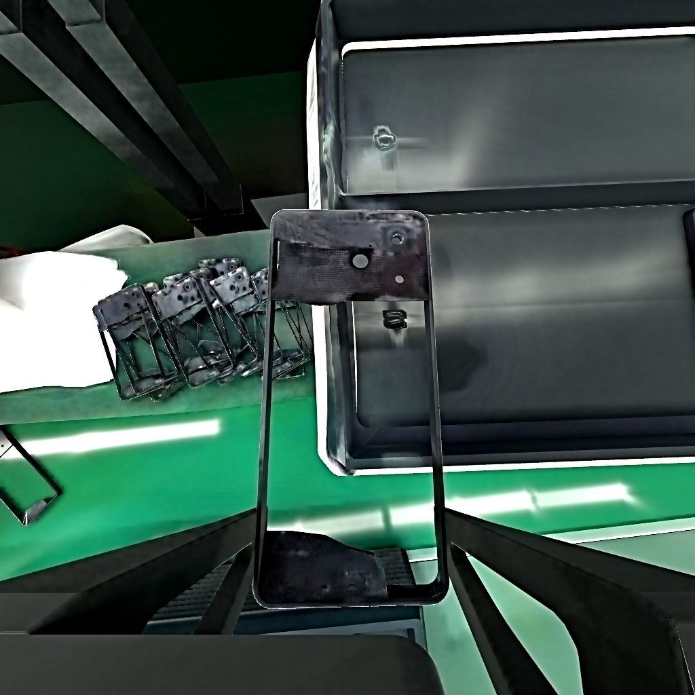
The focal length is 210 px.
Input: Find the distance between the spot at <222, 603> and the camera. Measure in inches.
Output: The spot at <222, 603> sits about 2.6 in away.
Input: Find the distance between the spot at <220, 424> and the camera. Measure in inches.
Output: The spot at <220, 424> sits about 14.7 in away.
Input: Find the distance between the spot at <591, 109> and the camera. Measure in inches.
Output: The spot at <591, 109> sits about 7.1 in away.
